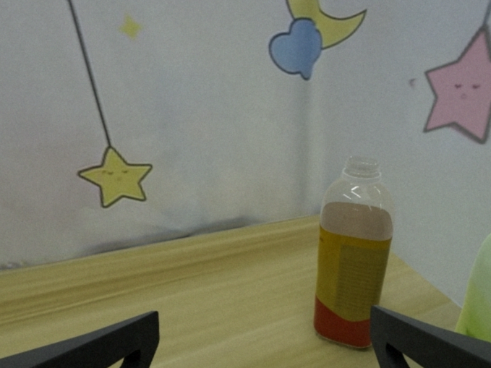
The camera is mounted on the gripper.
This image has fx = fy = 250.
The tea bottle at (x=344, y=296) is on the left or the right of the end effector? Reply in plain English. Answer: The answer is right.
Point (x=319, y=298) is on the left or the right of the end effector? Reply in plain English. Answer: The answer is right.
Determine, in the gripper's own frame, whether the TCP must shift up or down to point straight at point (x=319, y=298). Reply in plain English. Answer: The gripper should go down.
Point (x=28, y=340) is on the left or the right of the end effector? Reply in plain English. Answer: The answer is left.
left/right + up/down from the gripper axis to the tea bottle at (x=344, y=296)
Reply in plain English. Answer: It's 63 mm right and 47 mm down.
